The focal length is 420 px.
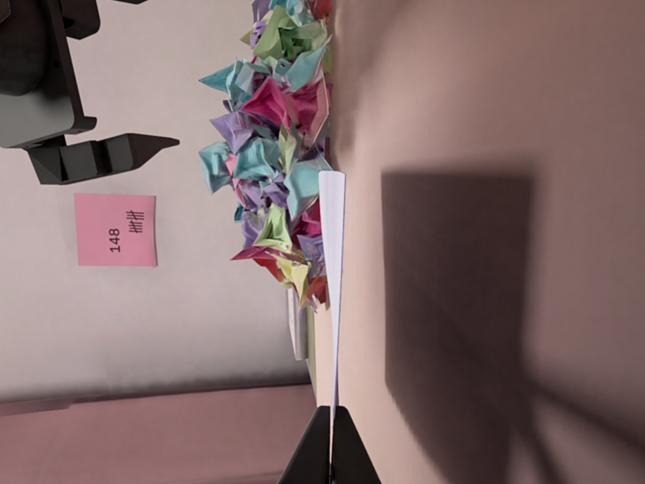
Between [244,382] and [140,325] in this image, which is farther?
[244,382]

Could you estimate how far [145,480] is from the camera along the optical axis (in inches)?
25.20

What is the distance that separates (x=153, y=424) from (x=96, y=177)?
0.584 m

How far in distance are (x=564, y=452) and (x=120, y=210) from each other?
818mm

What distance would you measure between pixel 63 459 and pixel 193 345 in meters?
0.283

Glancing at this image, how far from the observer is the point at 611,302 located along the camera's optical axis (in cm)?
8.7

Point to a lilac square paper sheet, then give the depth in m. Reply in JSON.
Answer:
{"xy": [331, 202], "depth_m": 0.139}

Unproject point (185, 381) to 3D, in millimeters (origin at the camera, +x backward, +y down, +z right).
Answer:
(-879, 292, -289)

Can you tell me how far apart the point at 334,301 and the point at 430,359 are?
0.245 ft

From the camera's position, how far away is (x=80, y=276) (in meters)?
0.801

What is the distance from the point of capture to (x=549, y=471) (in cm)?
11.0

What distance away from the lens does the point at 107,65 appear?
0.732 metres

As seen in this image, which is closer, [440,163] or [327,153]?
[440,163]

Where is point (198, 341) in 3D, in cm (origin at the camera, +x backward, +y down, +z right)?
(-86.6, 20.6, -25.6)

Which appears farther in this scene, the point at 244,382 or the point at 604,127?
the point at 244,382

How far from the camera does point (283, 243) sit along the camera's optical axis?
0.419 metres

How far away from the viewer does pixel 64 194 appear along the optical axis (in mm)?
766

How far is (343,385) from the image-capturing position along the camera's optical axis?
15.91 inches
